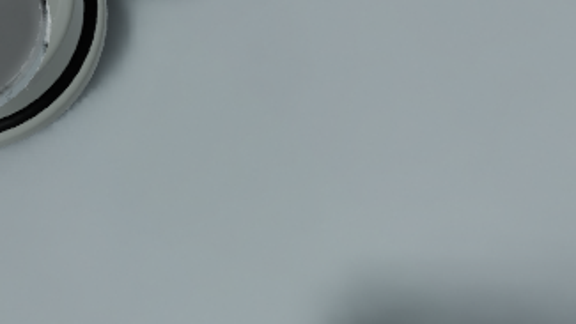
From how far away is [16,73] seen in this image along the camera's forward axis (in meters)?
0.144

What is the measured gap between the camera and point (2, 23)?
0.480ft

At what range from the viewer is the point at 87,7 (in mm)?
156

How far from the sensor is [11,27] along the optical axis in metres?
0.146

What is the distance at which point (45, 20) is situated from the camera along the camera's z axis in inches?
5.77

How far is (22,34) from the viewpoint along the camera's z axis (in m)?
0.146

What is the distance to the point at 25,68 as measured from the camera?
0.475 ft
